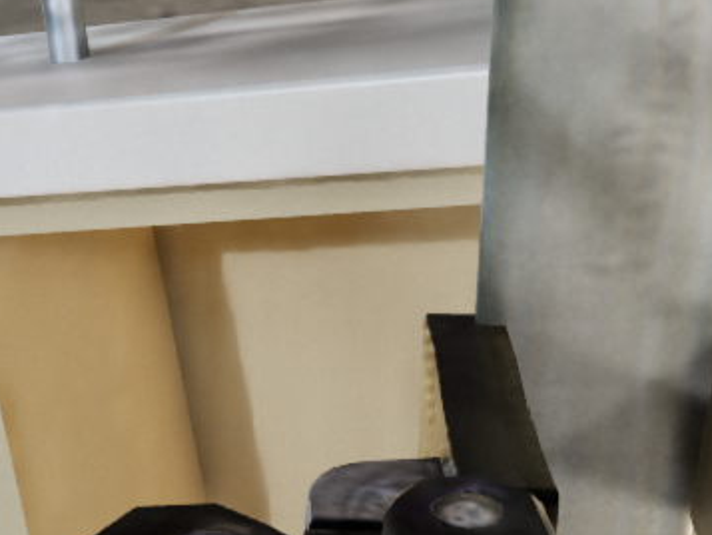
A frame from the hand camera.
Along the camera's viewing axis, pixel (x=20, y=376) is 393 millimetres out.
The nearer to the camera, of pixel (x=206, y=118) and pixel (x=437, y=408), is pixel (x=437, y=408).
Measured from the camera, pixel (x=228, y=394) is 454 millimetres away.
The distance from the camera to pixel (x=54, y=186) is 346 millimetres.
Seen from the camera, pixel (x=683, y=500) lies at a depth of 176 millimetres.
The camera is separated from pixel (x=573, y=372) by 168 millimetres.
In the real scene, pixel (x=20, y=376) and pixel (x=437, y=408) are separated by 253 millimetres, point to point.
